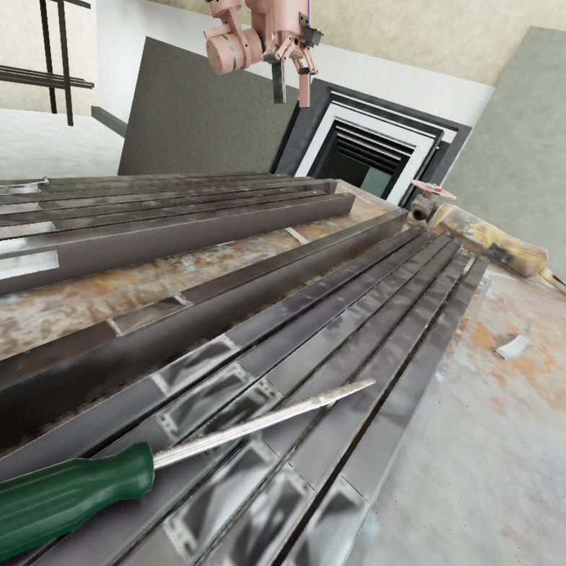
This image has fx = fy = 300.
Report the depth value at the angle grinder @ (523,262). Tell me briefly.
The camera is 50.0 centimeters from the angle grinder @ (523,262).
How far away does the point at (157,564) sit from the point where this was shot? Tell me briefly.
I'd estimate 11.9 centimeters.
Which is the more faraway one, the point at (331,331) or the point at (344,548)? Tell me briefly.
The point at (331,331), by depth.
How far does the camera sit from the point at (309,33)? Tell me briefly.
It's about 45.7 centimeters away.
